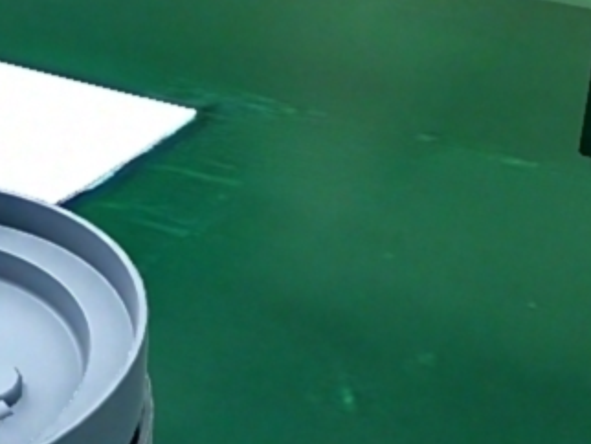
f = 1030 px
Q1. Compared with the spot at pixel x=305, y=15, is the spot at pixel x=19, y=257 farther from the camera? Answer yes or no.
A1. no

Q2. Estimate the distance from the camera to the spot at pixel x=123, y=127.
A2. 0.288 m

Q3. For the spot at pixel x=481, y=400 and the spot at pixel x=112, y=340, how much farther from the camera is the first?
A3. 0.077 m

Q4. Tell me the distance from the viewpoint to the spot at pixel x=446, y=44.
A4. 0.383 m

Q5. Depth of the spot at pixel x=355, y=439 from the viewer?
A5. 0.184 m

